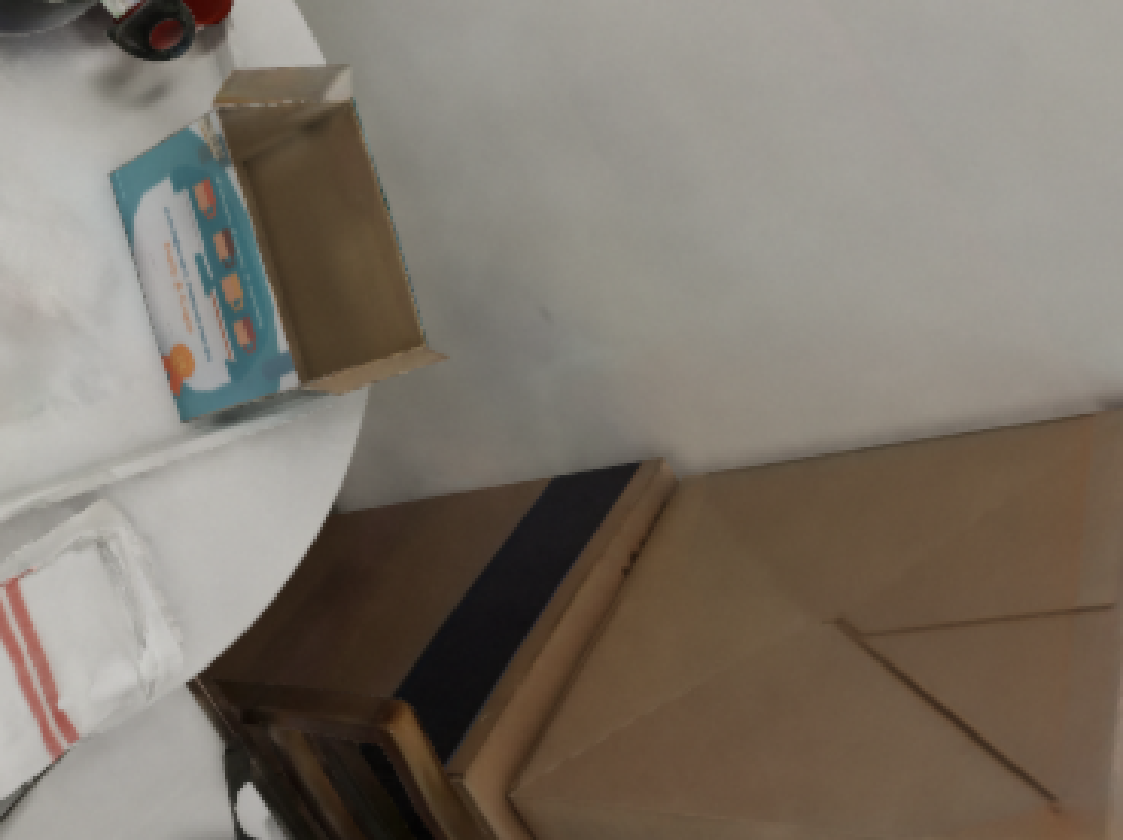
Operator: Give me the width of the cardboard box at x=281, y=302, please.
Robot: 0.227 m.
Operator: How far does the camera sit from the cardboard box at x=281, y=302?
Robot: 1.154 m.
Operator: Identify whichever of the white towel at x=7, y=652 and the tall carton at x=996, y=674 lies farther from the camera.
Robot: The tall carton.
